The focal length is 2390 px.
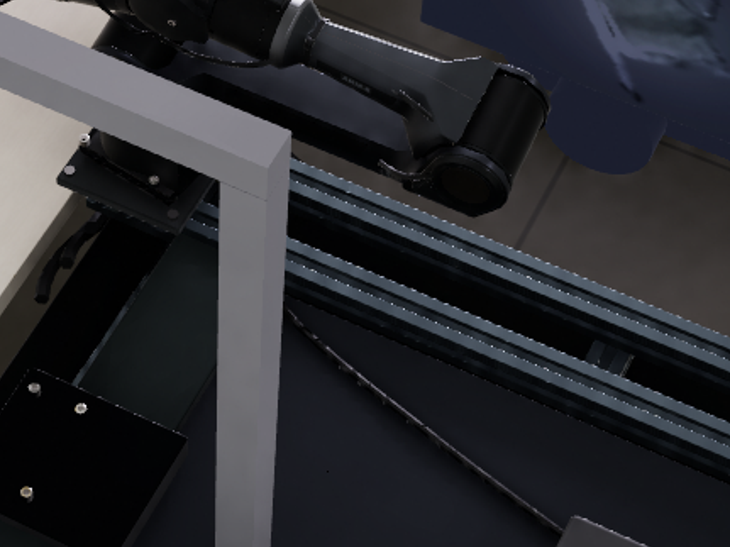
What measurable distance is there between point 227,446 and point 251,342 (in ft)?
0.451

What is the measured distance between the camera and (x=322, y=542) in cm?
175.1

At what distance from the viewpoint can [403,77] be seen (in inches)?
66.61

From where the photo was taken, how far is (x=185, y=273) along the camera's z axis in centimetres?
186.9

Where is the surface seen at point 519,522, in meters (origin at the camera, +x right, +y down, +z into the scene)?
(0.113, 0.183, 1.768)

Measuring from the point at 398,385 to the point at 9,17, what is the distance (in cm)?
55.8

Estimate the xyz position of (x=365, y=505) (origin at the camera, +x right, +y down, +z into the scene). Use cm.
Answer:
(0.0, 17.1, 177.1)

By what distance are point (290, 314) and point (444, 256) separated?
13.0 cm

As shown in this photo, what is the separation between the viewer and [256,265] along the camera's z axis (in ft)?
4.633

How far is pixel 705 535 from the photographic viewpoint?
1.768 meters

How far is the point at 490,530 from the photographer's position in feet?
5.784

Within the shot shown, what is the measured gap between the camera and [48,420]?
1771mm

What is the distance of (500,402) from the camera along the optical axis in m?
1.828

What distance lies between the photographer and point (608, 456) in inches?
71.04

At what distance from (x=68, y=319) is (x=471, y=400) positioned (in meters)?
0.326

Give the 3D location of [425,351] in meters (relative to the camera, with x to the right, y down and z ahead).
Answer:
(0.047, 0.060, 1.857)
